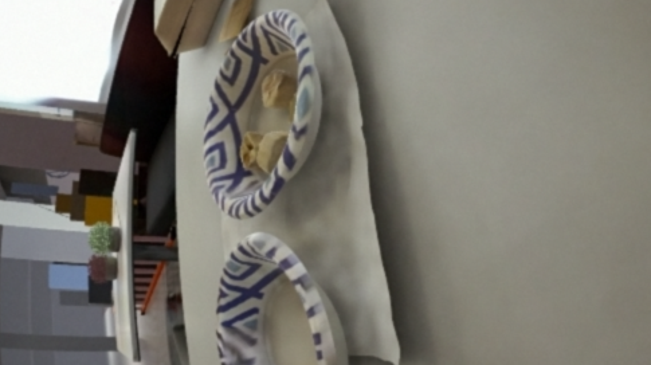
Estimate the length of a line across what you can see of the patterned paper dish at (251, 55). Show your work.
True size ≈ 14.1 cm
Edges: (237, 218), (289, 10)
Size in the image = √((289 − 237)² + (218 − 10)²) = 214 px
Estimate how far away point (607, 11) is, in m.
0.10
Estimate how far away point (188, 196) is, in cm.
49.3
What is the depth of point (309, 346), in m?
0.23
